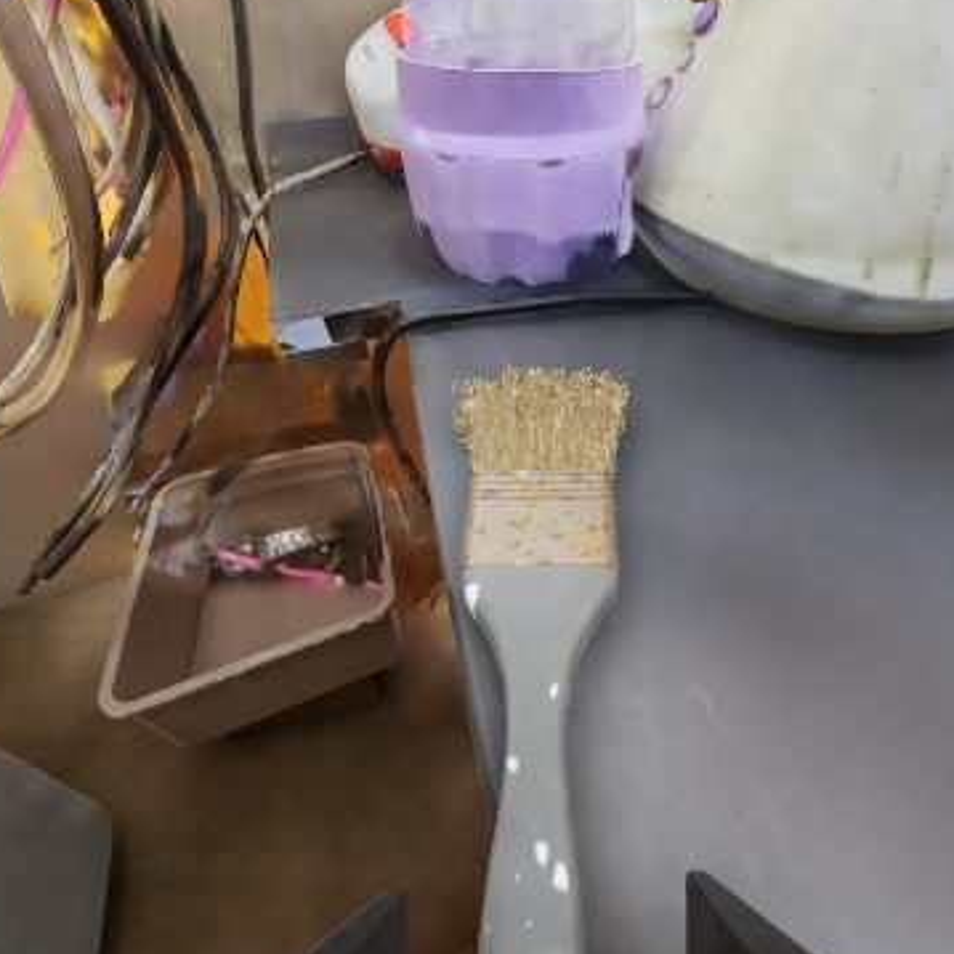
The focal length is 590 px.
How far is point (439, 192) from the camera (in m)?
0.25
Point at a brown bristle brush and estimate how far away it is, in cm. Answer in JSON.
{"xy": [532, 585], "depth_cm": 14.2}
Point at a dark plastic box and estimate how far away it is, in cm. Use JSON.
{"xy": [197, 623], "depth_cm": 54.1}
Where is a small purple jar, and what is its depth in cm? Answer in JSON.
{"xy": [469, 171], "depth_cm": 22.9}
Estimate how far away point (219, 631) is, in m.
0.54
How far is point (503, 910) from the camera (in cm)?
9.9
